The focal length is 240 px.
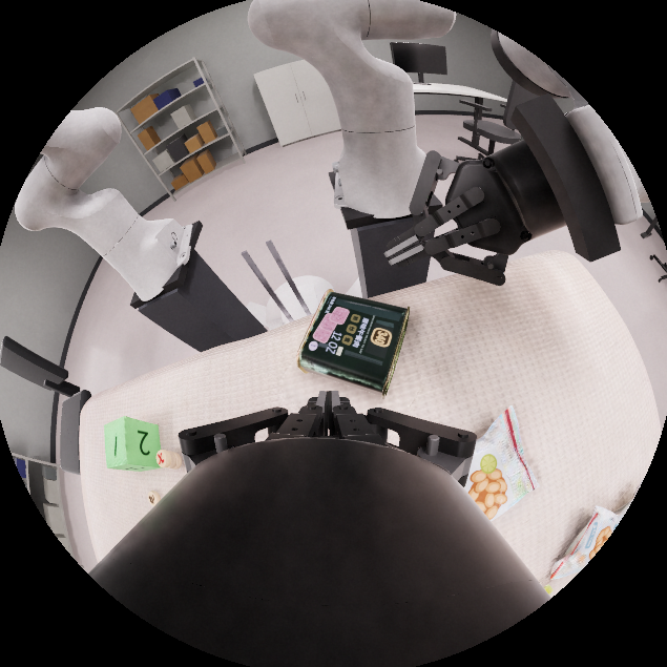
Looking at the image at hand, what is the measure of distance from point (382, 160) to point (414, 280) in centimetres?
28.5

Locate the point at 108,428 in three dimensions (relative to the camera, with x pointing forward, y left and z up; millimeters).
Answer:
(211, 324, -136)

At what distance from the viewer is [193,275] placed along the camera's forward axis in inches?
18.03

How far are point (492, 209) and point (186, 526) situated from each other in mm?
215

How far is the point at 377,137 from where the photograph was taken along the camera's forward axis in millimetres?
229

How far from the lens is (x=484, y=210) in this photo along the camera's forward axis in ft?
0.458

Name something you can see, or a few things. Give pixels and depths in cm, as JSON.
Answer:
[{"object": "green cube", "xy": [134, 449], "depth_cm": 20.8}]

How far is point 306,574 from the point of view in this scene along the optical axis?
11 mm

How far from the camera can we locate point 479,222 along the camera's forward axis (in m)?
0.145

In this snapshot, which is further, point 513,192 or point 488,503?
point 488,503

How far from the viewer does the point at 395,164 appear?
0.264m

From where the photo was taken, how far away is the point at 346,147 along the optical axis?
275 millimetres

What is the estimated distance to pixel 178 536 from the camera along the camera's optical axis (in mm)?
13

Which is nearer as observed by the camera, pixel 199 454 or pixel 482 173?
pixel 199 454

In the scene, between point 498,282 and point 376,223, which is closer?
point 498,282

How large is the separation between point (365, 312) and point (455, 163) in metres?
0.163

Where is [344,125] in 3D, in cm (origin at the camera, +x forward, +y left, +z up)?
(23.6, -1.5, 28.5)

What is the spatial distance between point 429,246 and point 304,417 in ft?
0.543
